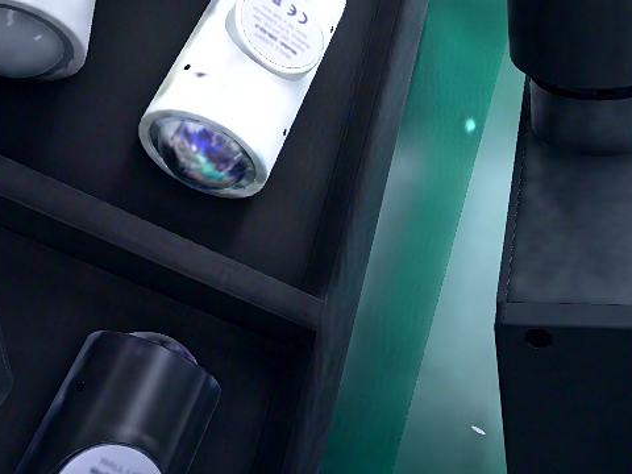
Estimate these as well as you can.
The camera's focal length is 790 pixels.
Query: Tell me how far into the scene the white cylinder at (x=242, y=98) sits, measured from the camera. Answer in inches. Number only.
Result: 11.5
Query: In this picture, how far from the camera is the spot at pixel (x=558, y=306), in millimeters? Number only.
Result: 153
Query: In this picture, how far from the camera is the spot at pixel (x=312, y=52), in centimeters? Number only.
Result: 31.2
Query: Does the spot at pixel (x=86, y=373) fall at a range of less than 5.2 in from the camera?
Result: nope
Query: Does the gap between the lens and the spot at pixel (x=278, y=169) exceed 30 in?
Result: nope
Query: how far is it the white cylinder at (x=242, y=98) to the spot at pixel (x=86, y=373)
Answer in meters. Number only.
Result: 0.112
